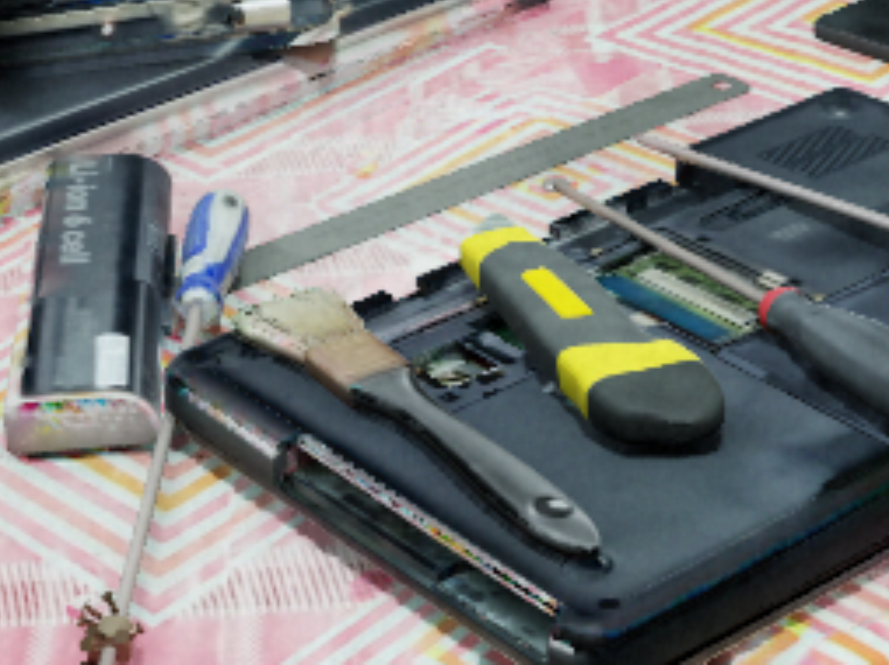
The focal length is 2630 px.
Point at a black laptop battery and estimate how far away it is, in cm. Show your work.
Location: (99, 215)
Endpoints: (24, 297), (174, 317)
Apparent size = sqrt((174 - 24)^2 + (317 - 297)^2) = 151 px
Physical size: about 5.5 cm
Depth = focal length * physical size / apparent size = 2630 * 5.5 / 151 = 95.8 cm
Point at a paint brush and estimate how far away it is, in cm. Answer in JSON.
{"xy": [390, 383], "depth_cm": 84.9}
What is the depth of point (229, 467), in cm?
88.9
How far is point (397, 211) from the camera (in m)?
1.055
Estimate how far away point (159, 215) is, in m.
1.033
